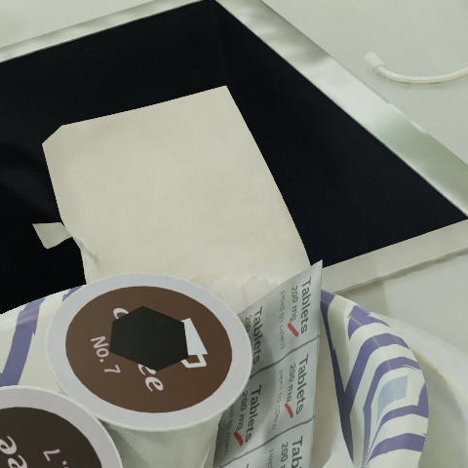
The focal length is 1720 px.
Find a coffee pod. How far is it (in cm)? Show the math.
Pixel: (140, 384)
Edge pixels: (108, 277), (205, 460)
Apparent size = √((205 - 108)² + (460 - 277)²) = 207 px
Real size ≈ 5.2 cm
Distance = focal length × real size / apparent size = 1720 × 5.2 / 207 = 43.2 cm
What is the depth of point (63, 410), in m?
0.400
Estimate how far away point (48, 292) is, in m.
0.812
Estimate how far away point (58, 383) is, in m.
0.407
